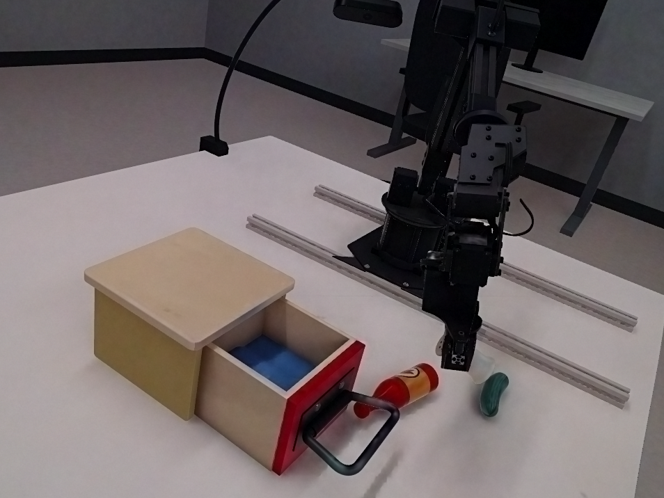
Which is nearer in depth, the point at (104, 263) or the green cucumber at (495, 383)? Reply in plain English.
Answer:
The point at (104, 263), I think.
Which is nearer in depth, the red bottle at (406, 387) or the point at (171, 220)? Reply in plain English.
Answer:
The red bottle at (406, 387), I think.
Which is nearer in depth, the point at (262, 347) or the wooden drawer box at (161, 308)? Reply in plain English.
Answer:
The wooden drawer box at (161, 308), I think.
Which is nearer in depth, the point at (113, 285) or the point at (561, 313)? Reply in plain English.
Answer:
The point at (113, 285), I think.
